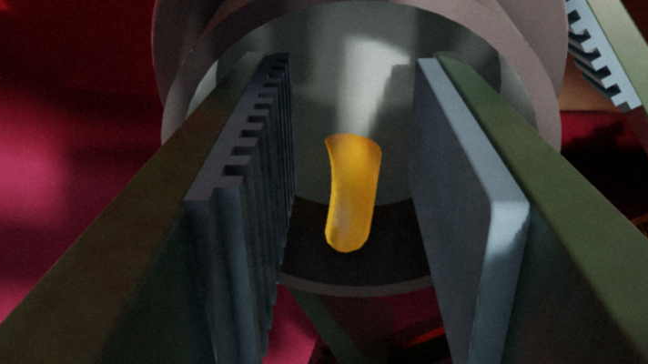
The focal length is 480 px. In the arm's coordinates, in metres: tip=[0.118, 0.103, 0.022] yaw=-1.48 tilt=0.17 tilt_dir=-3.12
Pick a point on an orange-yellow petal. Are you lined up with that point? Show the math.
Orange-yellow petal: pixel (348, 162)
Where the gripper would land: (350, 76)
Offset right in the image ≈ 0.001 m
Offset up in the image ≈ -0.016 m
Image right, in the arm's axes = (cos(yaw), sin(yaw)) = (cos(-1.48), sin(-1.48)) = (0.091, -0.996)
Image up, in the arm's axes = (-sin(yaw), cos(yaw)) = (0.996, 0.091)
Move = offset right * image right + offset up * image up = 0.001 * (0.091, -0.996) + (-0.016) * (0.996, 0.091) = (-0.016, -0.002) m
Target = tip + move = (0.118, 0.103) + (-0.016, -0.002) = (0.102, 0.101) m
Length of the move = sqrt((-0.016)^2 + (-0.002)^2) = 0.016 m
Lined up (within 0.02 m)? 0.016 < 0.02, so yes
